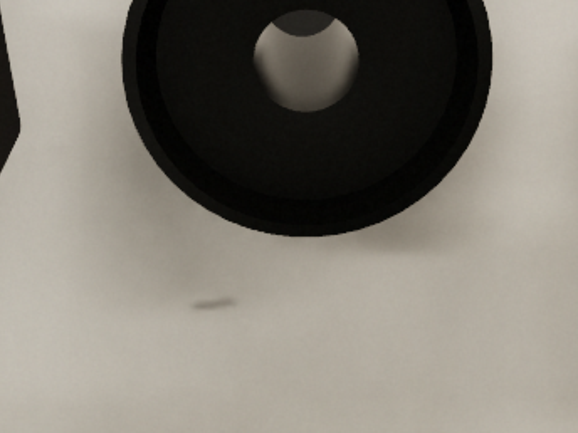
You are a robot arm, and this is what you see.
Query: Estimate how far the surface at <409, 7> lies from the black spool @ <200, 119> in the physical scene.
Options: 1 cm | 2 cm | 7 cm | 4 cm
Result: 2 cm
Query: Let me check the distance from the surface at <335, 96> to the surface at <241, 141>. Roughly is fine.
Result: 1 cm
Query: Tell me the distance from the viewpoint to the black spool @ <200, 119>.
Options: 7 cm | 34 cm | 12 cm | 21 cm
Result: 7 cm
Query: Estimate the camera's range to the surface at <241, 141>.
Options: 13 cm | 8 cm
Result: 8 cm
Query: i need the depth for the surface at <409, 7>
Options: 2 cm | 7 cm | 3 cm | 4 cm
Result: 7 cm
